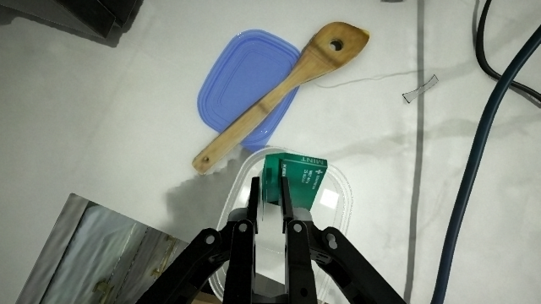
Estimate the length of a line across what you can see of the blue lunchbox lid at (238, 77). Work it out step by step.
Actual size ≈ 16.2 cm
Endpoints: (200, 116), (279, 37)
Size in pixels = √((279 − 200)² + (116 − 37)²) = 112 px
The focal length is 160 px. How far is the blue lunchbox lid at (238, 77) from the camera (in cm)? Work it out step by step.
Depth = focal length × actual size ÷ size in pixels = 160 × 16.2 ÷ 112 = 23.1 cm
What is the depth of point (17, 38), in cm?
24.4
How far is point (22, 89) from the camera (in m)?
0.237
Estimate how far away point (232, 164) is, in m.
0.224
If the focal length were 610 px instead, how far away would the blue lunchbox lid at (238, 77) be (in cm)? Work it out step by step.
Depth = focal length × actual size ÷ size in pixels = 610 × 16.2 ÷ 112 = 88.2 cm
